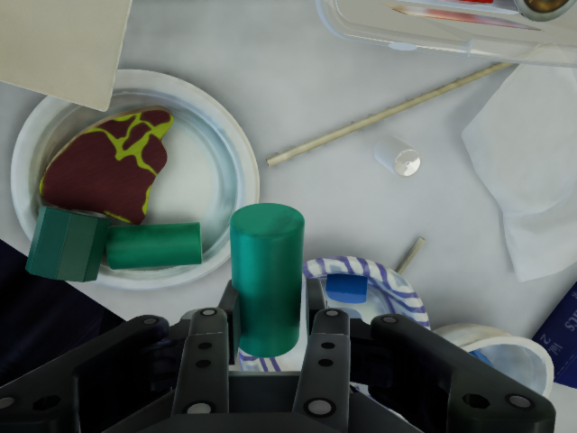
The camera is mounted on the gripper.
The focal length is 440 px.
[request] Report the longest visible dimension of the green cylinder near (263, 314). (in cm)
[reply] around 6.5 centimetres
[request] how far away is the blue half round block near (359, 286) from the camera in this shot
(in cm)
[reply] around 32.9 centimetres
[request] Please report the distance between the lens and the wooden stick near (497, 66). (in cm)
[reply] around 31.0 centimetres
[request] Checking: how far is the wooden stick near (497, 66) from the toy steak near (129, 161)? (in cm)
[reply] around 26.0 centimetres
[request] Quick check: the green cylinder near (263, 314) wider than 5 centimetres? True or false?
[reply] false
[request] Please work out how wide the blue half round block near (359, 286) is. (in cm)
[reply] around 3.0 centimetres
